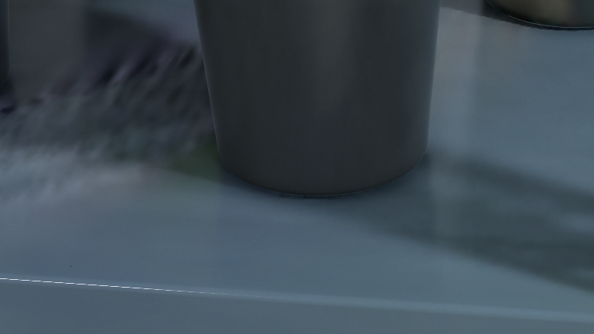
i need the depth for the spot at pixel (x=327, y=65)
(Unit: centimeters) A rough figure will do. 63 cm
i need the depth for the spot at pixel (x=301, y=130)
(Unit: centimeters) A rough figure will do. 64 cm
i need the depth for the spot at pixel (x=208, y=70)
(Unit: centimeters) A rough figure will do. 65 cm
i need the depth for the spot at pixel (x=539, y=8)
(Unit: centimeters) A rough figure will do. 75 cm
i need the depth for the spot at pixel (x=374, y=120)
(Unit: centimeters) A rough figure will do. 64 cm
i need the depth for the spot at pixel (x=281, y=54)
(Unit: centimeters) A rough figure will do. 63 cm
